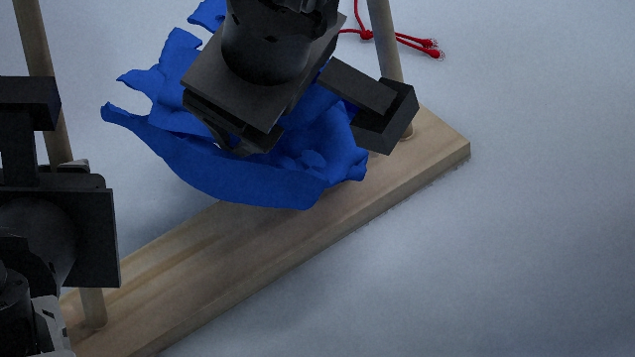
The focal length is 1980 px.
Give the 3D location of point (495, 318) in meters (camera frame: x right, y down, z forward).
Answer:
(0.122, 0.096, 1.358)

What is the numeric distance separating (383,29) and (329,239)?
0.155m

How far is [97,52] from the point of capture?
160.0cm

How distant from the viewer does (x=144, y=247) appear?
4.640 ft

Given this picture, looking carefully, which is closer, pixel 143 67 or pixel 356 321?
pixel 356 321

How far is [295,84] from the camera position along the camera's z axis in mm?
1259

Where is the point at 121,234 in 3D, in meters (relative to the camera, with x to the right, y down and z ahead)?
(-0.144, 0.041, 1.451)

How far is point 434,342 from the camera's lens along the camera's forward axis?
1.349m

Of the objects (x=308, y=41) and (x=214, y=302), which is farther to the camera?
(x=214, y=302)

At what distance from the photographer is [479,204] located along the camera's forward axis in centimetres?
143.7

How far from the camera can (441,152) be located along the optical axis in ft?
4.772

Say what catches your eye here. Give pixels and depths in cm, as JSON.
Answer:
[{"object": "red cord", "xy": [426, 41], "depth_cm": 156.0}]

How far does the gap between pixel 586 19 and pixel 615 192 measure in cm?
19.5

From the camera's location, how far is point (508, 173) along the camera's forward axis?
1458 millimetres

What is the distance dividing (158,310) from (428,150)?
23.9 cm

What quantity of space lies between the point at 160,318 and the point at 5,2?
41.1 centimetres

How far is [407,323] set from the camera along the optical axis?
1363 mm

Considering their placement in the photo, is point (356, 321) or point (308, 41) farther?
point (356, 321)
